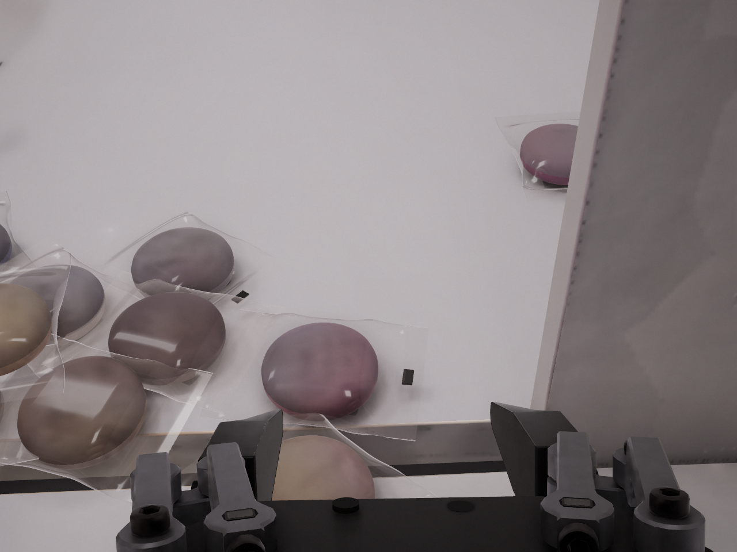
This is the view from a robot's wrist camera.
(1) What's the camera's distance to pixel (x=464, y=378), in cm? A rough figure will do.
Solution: 32 cm
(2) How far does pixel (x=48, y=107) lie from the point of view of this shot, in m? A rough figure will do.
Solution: 0.49 m
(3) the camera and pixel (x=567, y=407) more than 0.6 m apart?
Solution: nope
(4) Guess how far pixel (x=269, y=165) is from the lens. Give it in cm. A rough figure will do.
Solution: 43 cm
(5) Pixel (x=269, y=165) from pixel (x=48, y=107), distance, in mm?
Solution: 160 mm
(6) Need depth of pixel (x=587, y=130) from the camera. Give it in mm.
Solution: 203 mm
